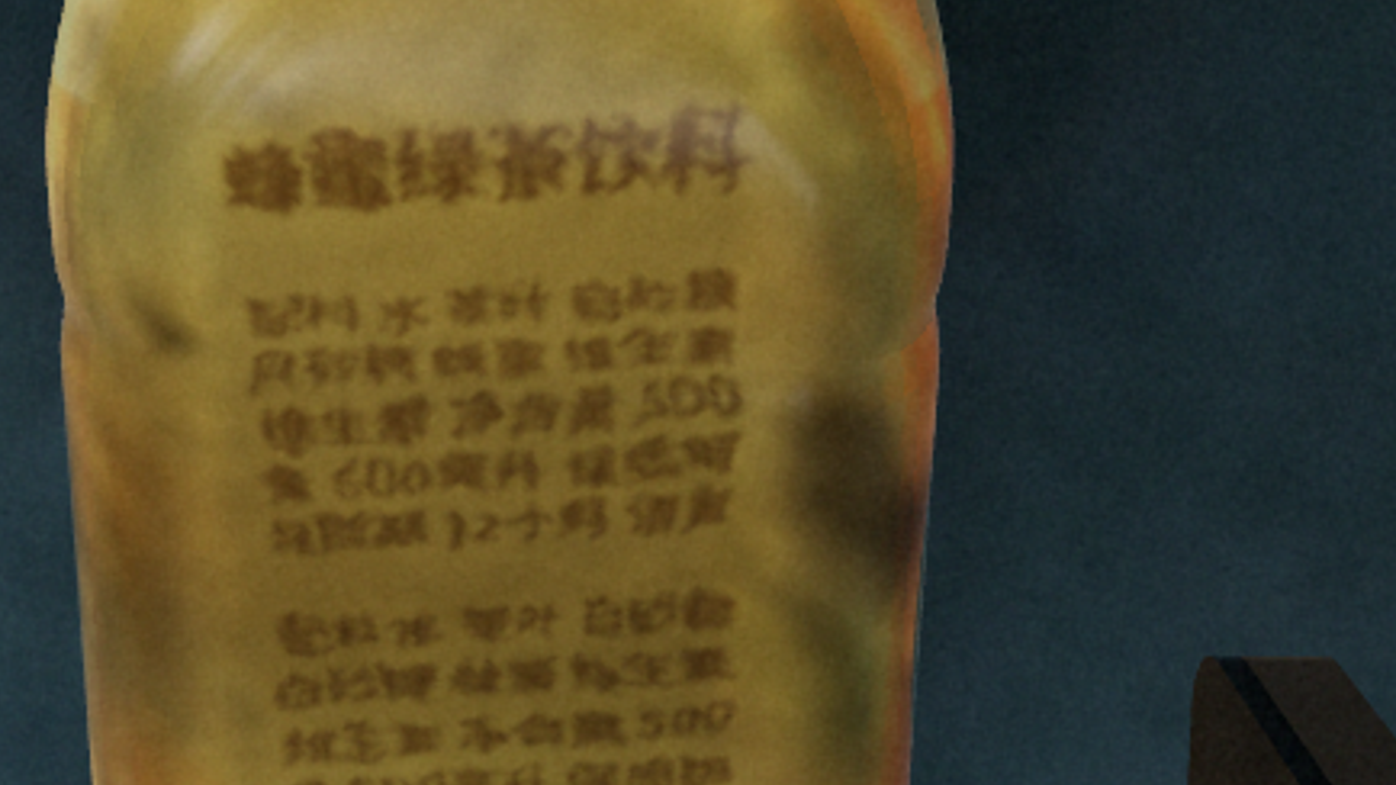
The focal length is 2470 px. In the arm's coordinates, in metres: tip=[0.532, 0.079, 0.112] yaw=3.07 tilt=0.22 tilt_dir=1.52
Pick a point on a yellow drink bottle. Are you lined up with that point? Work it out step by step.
Yellow drink bottle: at (657, 69)
Where the gripper would land: (508, 623)
Offset right in the picture ~ 0.008 m
Offset up in the picture ~ 0.039 m
Picture right, in the arm's axes = (cos(yaw), sin(yaw)) = (cos(3.07), sin(3.07)) = (-0.997, 0.072)
Picture up, in the arm's axes = (-sin(yaw), cos(yaw)) = (-0.072, -0.997)
Move = offset right * picture right + offset up * picture up = 0.008 * (-0.997, 0.072) + 0.039 * (-0.072, -0.997) = (-0.011, -0.038) m
New position = tip + move = (0.532, 0.079) + (-0.011, -0.038) = (0.521, 0.041) m
Distance to move = sqrt((-0.011)**2 + (-0.038)**2) = 0.040 m
Lined up (within 0.02 m)? 0.040 >= 0.02, so no
